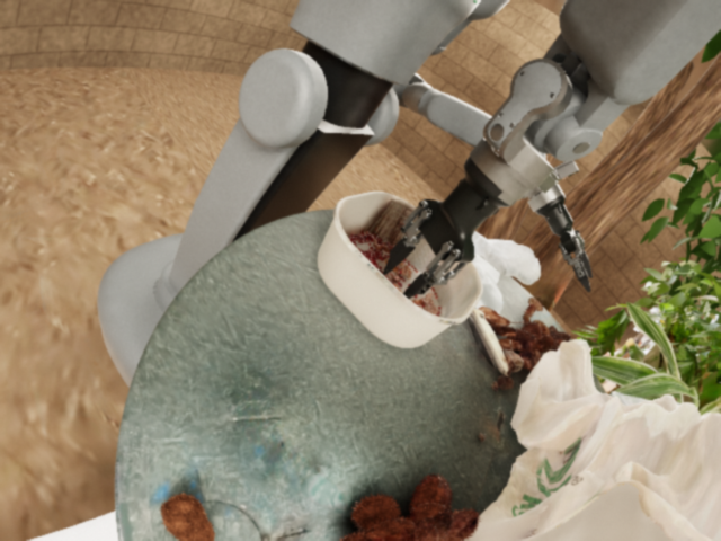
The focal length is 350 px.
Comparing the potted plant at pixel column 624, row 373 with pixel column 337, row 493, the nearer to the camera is pixel column 337, row 493.
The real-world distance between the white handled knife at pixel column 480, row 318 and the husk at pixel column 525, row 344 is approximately 10.1 cm.
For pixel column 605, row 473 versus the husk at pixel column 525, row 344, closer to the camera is pixel column 605, row 473.
